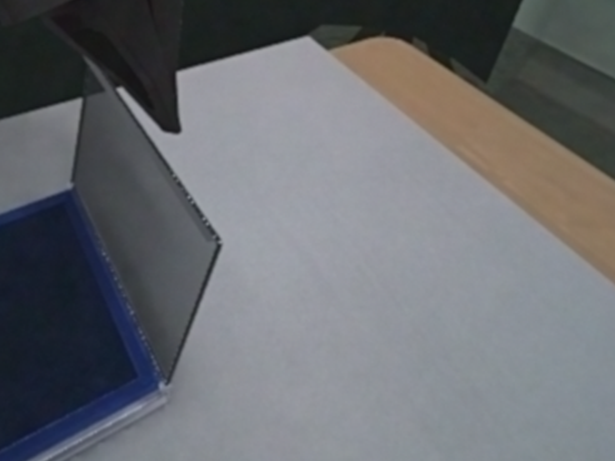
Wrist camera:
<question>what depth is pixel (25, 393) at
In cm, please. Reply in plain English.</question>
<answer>The camera is separated from pixel (25, 393) by 20 cm.</answer>
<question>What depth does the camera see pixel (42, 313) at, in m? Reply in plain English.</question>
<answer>The camera is separated from pixel (42, 313) by 0.22 m.</answer>
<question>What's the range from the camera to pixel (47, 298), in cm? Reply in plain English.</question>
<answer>Relative to the camera, pixel (47, 298) sits at a depth of 23 cm.</answer>
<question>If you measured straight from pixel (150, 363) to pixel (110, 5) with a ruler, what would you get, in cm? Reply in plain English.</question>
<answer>The distance from pixel (150, 363) to pixel (110, 5) is 15 cm.</answer>
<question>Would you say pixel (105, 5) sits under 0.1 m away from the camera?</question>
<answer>No.</answer>
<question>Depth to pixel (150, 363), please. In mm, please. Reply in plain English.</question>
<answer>The z-distance from the camera to pixel (150, 363) is 216 mm.</answer>
